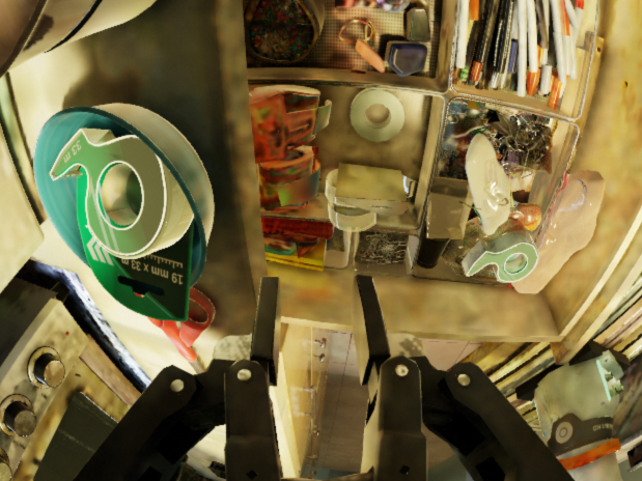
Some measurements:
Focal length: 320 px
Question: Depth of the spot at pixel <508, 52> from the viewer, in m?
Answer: 0.229 m.

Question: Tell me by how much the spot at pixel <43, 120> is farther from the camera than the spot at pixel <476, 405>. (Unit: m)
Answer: 0.077 m.

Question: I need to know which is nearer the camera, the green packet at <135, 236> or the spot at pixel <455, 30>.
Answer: The green packet at <135, 236>.

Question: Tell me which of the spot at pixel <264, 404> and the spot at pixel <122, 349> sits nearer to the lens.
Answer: The spot at pixel <264, 404>.

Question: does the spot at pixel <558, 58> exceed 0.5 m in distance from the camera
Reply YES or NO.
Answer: NO.

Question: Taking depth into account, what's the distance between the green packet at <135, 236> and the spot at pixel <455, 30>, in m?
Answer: 0.279 m.

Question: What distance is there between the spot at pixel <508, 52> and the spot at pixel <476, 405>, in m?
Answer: 0.302 m.

